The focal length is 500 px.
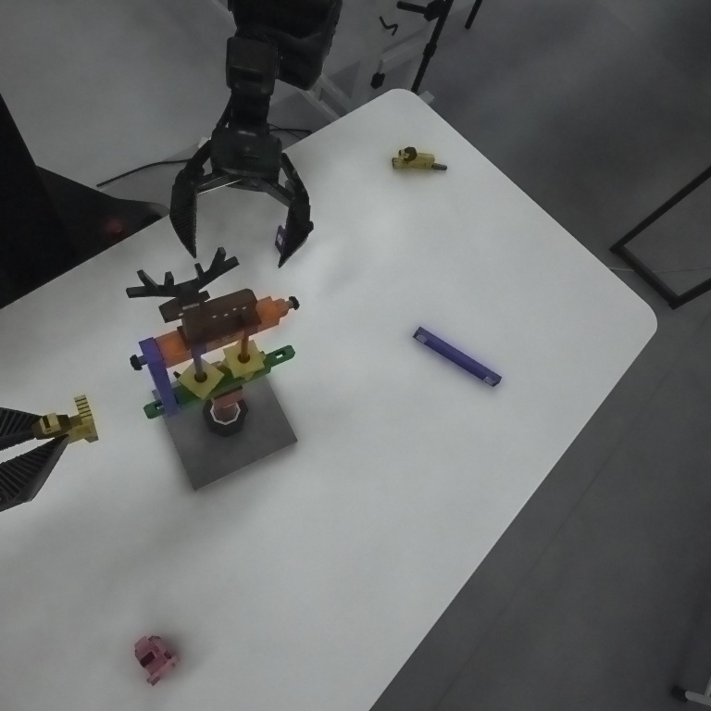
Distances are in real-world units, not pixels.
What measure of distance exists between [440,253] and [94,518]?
1.850 feet

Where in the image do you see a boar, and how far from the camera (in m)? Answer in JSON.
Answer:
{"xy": [147, 660], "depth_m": 0.435}

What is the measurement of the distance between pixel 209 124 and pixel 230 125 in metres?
1.324

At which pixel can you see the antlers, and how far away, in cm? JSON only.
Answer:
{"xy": [188, 294], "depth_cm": 29.0}

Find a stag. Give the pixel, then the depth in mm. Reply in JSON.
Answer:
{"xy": [213, 325], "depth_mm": 351}

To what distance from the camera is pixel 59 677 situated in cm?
46.1

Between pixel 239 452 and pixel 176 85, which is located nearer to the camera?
pixel 239 452

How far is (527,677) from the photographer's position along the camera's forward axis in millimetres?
1294

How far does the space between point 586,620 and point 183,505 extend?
1.316 metres

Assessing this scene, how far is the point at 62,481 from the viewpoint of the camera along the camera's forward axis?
1.714 ft

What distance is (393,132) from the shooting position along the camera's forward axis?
32.49 inches

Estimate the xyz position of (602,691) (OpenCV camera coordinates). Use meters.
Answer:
(0.656, 0.893, 1.324)

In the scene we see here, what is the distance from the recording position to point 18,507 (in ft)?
1.656

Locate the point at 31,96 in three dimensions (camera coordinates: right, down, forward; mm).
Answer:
(-1045, -834, 1603)

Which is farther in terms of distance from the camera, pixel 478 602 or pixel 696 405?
pixel 696 405

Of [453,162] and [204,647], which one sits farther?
[453,162]

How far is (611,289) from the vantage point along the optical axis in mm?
799

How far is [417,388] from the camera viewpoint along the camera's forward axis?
0.655 m

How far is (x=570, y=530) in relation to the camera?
1.474 metres

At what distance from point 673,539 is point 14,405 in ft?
5.777
